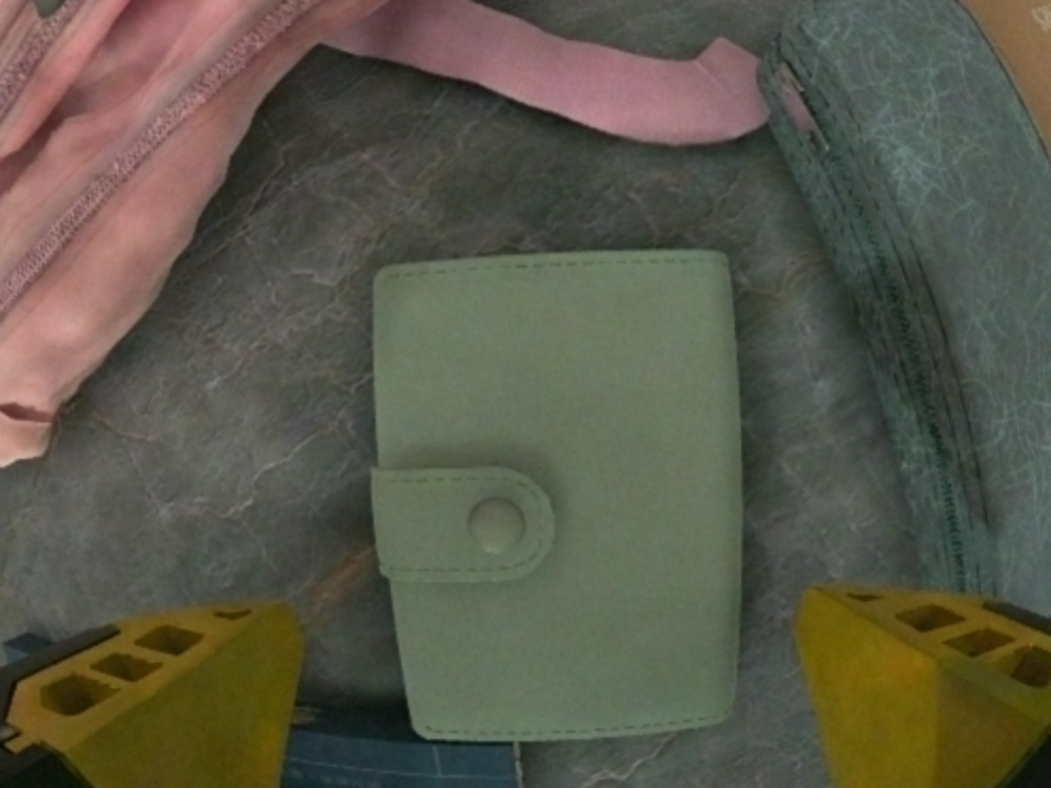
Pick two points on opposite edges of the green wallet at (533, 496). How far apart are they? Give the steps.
Real span ≈ 7.3 cm
Edge pixels: (372, 504), (740, 487)
Span in the image = √((740 - 372)² + (504 - 487)²) = 368 px
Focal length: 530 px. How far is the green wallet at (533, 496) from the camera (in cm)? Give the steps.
Depth = focal length · real span / span in the image = 530 · 7.3 / 368 = 10.5 cm
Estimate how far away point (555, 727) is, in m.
0.099
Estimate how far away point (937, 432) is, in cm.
9.7
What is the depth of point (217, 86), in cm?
6.9
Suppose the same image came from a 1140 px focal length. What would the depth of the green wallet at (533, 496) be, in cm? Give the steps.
Depth = focal length · real span / span in the image = 1140 · 7.3 / 368 = 22.6 cm
